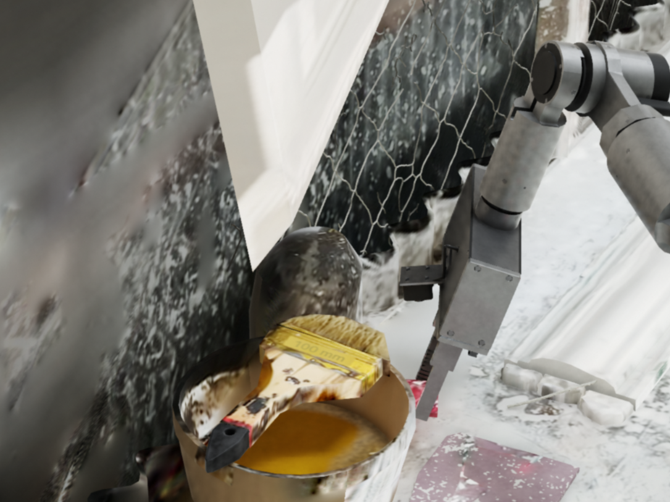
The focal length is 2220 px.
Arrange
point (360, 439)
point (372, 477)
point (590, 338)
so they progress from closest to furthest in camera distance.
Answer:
point (372, 477) → point (360, 439) → point (590, 338)

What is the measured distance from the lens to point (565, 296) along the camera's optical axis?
6.618 ft

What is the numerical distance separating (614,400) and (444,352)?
0.175m

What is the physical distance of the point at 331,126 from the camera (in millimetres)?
1775

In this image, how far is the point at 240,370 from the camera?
1.837 meters

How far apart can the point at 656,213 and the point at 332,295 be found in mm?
376

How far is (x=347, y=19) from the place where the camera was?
172.1cm

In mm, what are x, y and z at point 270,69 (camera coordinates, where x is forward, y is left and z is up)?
(1629, 48, 133)

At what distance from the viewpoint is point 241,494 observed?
169.9 cm

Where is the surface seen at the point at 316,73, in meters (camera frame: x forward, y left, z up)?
(1.708, 0.014, 0.136)

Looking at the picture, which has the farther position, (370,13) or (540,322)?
(540,322)

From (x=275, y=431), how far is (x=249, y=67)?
1.164 feet

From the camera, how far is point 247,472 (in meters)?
1.681

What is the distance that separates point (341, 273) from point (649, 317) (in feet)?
0.980

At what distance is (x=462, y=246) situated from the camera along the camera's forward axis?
175.3 centimetres

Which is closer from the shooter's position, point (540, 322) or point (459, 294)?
point (459, 294)

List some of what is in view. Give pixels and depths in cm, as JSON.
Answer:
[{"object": "white panel", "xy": [279, 5], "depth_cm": 160.0}, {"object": "wide paint brush", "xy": [294, 351], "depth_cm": 179.2}]

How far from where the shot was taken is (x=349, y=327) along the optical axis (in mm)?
1823
